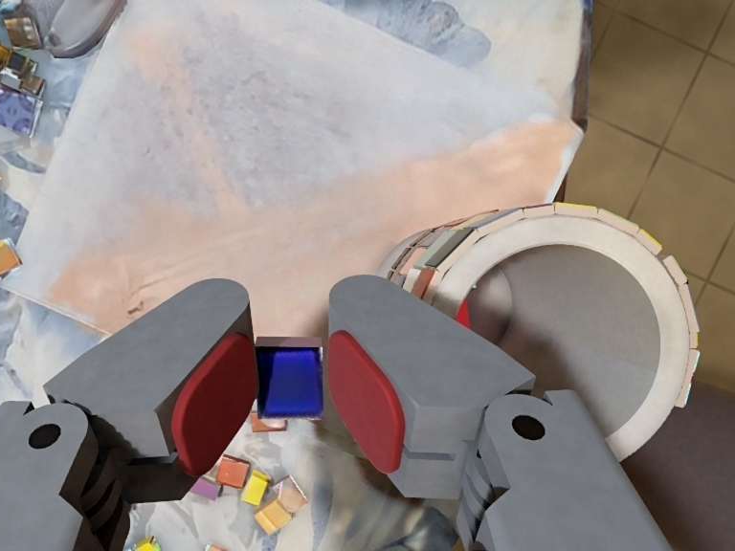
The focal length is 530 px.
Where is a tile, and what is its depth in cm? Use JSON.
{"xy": [282, 376], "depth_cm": 15.4}
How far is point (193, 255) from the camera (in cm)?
33.0
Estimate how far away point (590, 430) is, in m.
0.099
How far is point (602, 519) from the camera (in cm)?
8.5
